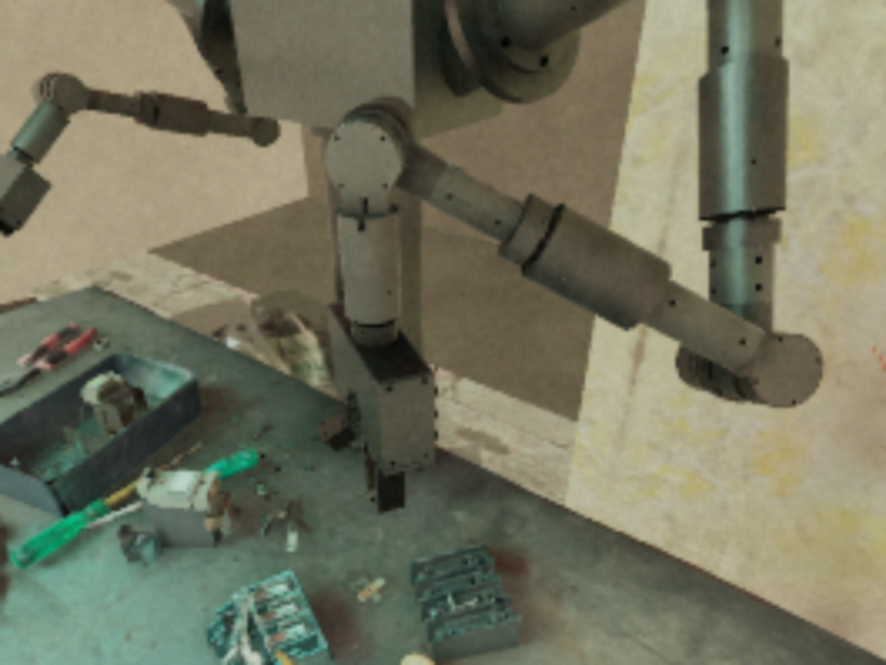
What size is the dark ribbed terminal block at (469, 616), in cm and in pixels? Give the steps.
Actual span ~ 9.1 cm
Endpoints: (451, 551), (480, 654)
Span in pixels = sqrt((480 - 451)**2 + (654 - 551)**2) = 107 px
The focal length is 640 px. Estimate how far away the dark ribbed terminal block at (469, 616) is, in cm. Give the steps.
Depth = focal length * actual span / span in pixels = 640 * 9.1 / 107 = 54.4 cm
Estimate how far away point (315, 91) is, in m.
0.764
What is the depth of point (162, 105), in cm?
105.3
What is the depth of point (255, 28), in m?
0.780
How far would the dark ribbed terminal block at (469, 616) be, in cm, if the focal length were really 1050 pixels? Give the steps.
Depth = focal length * actual span / span in pixels = 1050 * 9.1 / 107 = 89.3 cm
